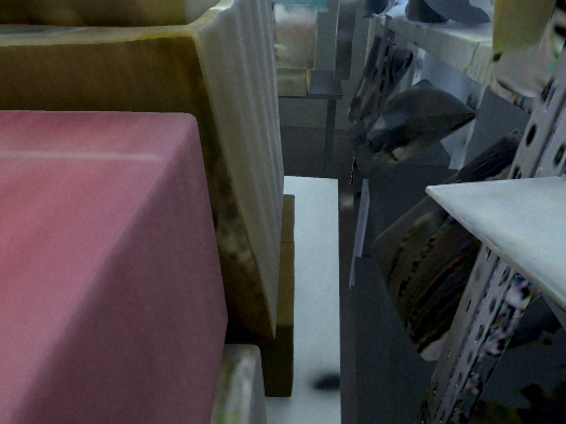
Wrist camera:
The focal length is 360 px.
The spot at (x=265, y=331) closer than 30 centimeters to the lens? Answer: Yep.
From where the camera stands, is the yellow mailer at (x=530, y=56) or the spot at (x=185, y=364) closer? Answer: The spot at (x=185, y=364) is the nearer one.
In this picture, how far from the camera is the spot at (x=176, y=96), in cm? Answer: Somewhere near 13.5 centimeters.
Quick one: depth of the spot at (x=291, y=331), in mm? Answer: 243 millimeters.
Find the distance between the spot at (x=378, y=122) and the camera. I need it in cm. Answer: It's roughly 113.2 centimeters from the lens.
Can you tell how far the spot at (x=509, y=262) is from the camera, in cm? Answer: Approximately 11.6 centimeters.
